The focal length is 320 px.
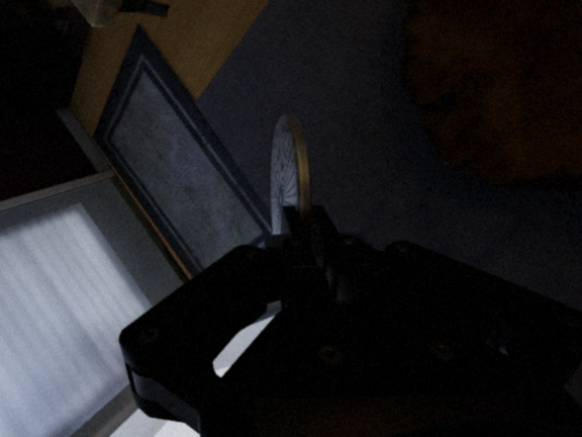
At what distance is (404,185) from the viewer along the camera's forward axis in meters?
0.29

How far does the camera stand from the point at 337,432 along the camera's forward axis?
0.204 ft

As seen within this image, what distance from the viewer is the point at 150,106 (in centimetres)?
142.9

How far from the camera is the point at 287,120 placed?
17.9cm

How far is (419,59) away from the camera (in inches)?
8.00

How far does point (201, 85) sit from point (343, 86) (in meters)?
1.14

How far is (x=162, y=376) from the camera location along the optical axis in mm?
78

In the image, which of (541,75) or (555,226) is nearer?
(541,75)

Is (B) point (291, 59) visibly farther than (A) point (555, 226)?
Yes

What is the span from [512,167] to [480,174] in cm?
1.6

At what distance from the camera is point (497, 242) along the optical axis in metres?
0.27

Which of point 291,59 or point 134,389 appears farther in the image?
point 291,59

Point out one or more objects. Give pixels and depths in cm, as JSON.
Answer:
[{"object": "round coaster", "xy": [291, 181], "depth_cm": 17.1}]

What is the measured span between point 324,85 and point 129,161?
164.6 cm

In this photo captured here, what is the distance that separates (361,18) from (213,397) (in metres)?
0.28

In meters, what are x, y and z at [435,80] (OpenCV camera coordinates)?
(0.086, -0.083, 0.206)

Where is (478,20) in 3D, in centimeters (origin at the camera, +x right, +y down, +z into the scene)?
(10.6, -11.4, 20.0)

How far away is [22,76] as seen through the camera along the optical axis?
137.4cm
